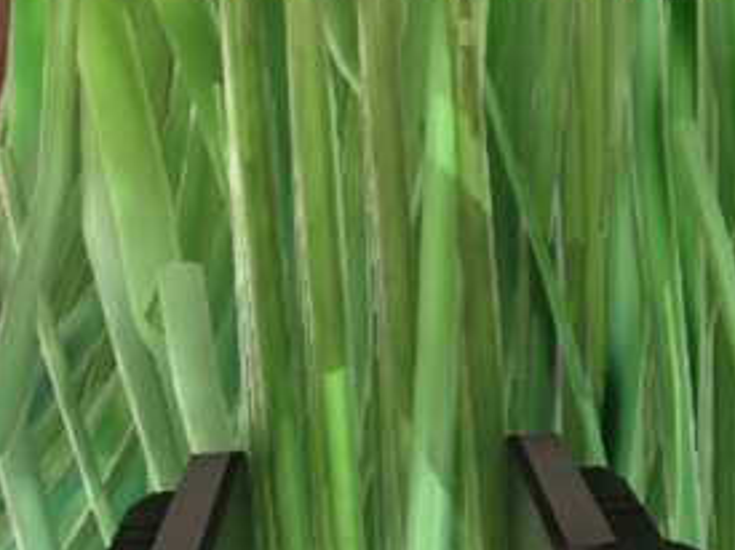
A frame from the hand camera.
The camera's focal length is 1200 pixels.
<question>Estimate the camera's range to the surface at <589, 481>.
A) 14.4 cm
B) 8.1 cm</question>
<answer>A)</answer>
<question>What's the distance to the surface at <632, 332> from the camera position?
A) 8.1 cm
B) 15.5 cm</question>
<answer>B)</answer>
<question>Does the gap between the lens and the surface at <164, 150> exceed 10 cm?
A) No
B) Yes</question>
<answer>B)</answer>
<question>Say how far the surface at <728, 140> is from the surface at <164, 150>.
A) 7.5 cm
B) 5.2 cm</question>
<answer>A)</answer>
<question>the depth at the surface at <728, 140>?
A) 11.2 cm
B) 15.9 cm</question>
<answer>B)</answer>
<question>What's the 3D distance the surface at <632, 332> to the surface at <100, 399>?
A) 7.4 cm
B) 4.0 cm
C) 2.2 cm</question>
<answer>A)</answer>
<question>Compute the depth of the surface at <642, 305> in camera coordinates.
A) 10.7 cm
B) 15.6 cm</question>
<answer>B)</answer>
